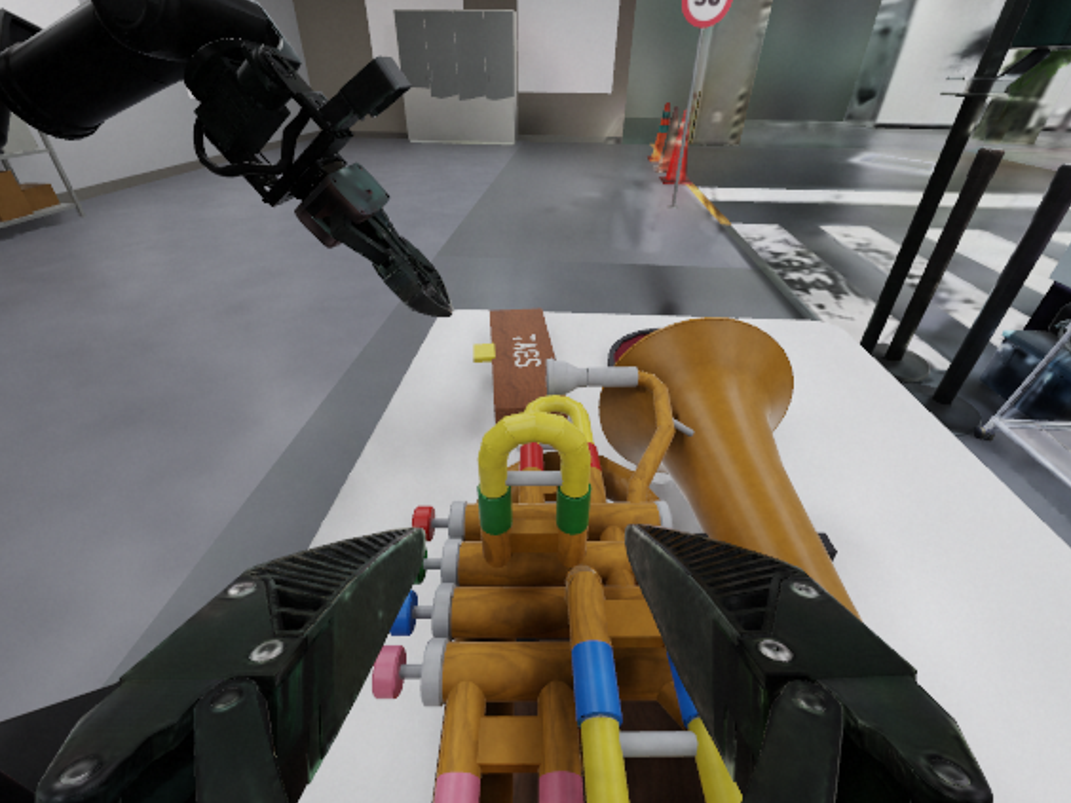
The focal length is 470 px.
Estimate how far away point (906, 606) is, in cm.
33.6
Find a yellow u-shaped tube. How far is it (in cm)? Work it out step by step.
Position in the image: (500, 448)
Opposite edges: (478, 453), (590, 453)
Apparent size = 590 - 478 = 112 px
Physical size ≈ 4.4 cm
Depth = focal length * physical size / apparent size = 470 * 4.4 / 112 = 18.5 cm
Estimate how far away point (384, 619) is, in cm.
12.0
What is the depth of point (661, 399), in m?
0.325
